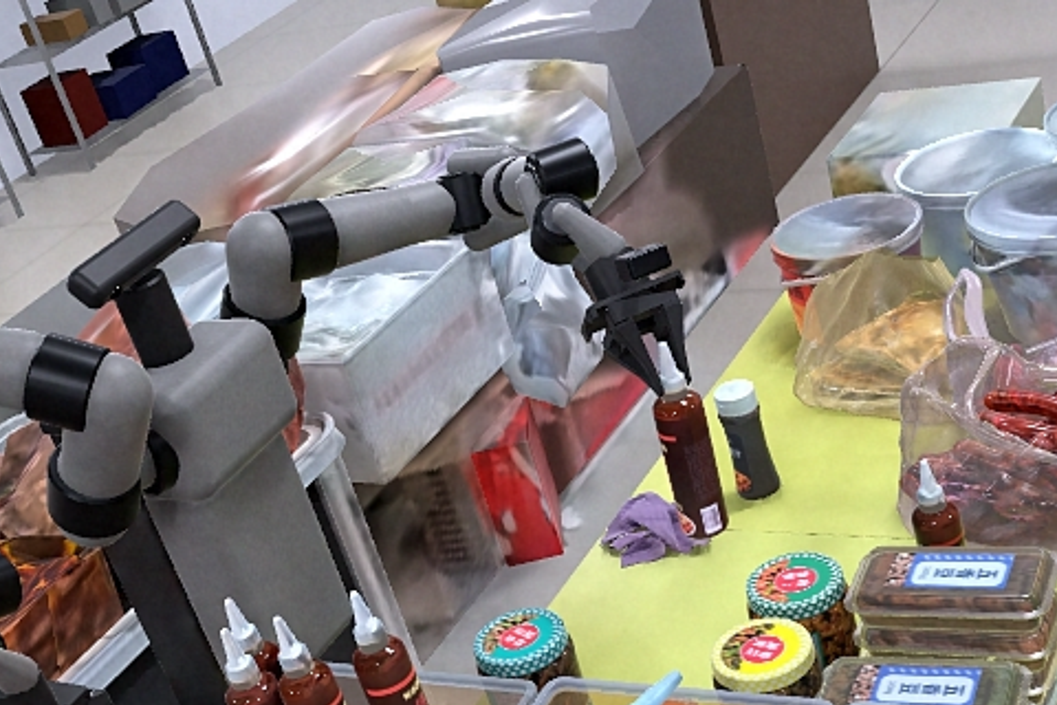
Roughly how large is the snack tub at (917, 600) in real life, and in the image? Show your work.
Real size ~ 18.6 cm
Edges: (848, 589), (1054, 589)
Size in pixels = 1054 - 848 = 206 px
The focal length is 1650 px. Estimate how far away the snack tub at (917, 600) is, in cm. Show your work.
Depth = focal length * real size / size in pixels = 1650 * 18.6 / 206 = 149.0 cm
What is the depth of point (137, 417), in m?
1.595
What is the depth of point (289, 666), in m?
1.451
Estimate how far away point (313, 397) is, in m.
3.070
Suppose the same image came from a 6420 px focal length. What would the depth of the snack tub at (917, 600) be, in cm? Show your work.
Depth = focal length * real size / size in pixels = 6420 * 18.6 / 206 = 579.7 cm
